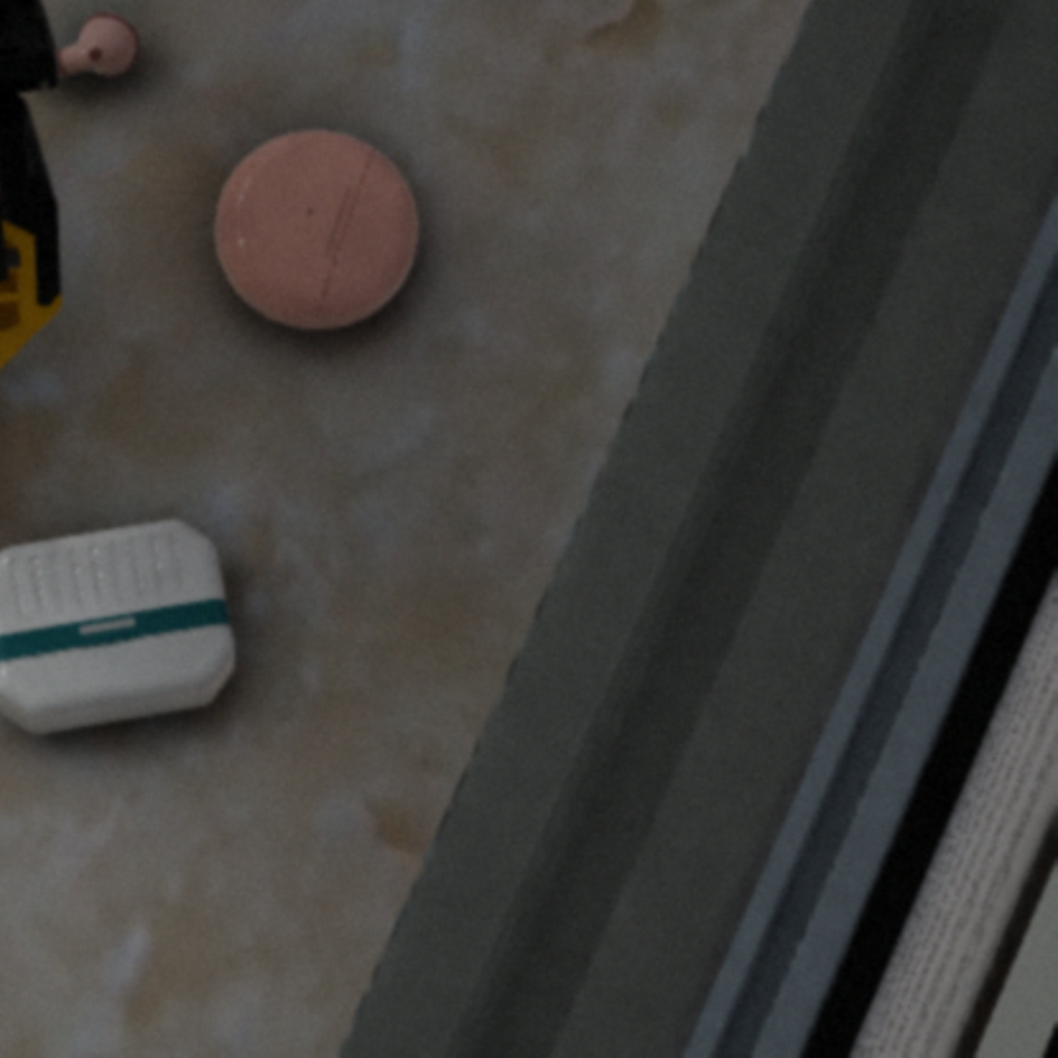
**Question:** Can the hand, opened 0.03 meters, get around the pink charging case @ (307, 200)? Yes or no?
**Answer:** no

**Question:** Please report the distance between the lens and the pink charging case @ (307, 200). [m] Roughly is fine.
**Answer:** about 1.8 meters

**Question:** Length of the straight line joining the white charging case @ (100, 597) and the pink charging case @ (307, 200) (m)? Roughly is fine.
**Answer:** about 0.1 meters

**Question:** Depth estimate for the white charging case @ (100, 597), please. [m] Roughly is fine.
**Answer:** about 1.7 meters

